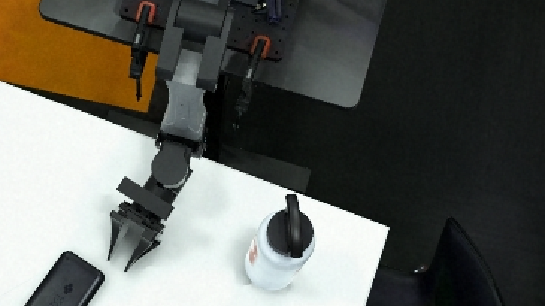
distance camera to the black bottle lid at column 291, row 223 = 1.2 m
